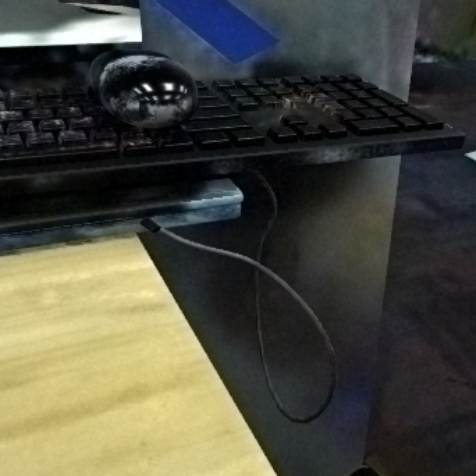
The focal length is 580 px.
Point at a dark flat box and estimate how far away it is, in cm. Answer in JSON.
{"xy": [202, 199], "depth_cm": 34.4}
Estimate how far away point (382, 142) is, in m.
0.382
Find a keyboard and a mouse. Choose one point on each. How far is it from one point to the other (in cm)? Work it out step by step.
Keyboard: at (35, 137), depth ≈ 33.9 cm
Mouse: at (130, 84), depth ≈ 33.5 cm
Difference in the image plane ≈ 6.4 cm
Depth difference = 33.9 − 33.5 = 0.4 cm
Total distance = √(difference in the image plane² + depth difference²) = √(6.4² + 0.4²) = 6.4 cm
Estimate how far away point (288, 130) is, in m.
0.375
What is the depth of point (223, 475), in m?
0.206
